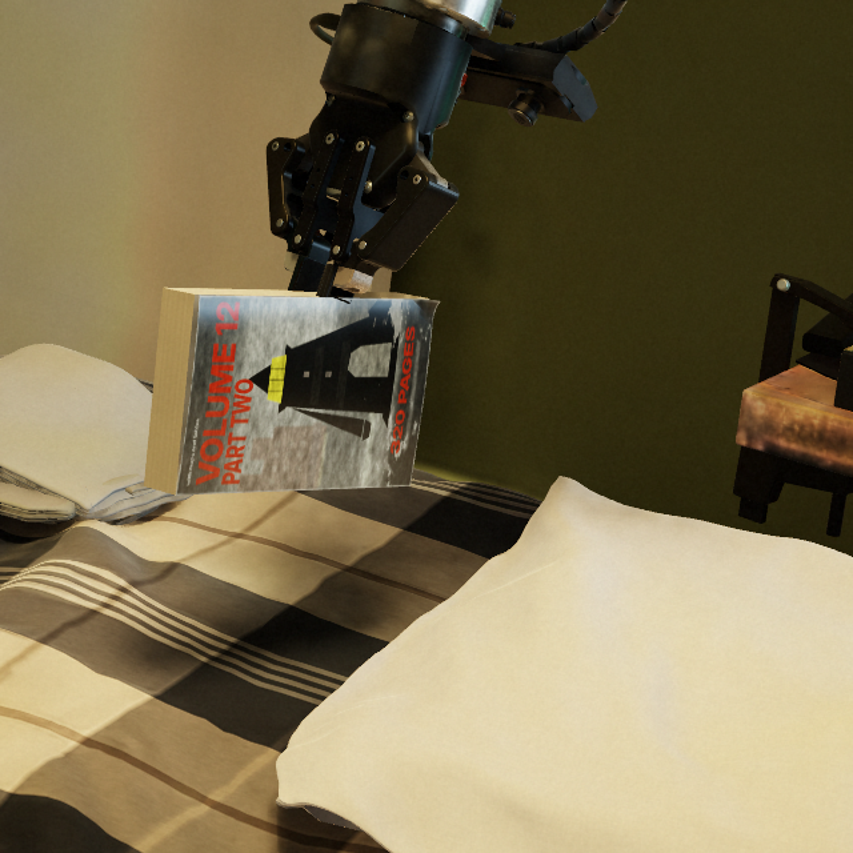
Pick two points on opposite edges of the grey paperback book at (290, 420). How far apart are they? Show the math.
Physical size ~ 10.9 cm
Opposite edges: (289, 490), (293, 292)
Size in the image = sqrt((293 - 289)**2 + (490 - 292)**2) = 198 px
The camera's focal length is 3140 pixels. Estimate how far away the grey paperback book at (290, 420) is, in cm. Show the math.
Depth = focal length * physical size / size in the image = 3140 * 10.9 / 198 = 172.9 cm
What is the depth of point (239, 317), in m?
1.648
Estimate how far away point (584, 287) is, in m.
3.576
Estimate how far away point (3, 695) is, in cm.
165.6
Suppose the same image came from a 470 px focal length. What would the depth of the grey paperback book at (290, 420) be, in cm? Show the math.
Depth = focal length * physical size / size in the image = 470 * 10.9 / 198 = 25.9 cm
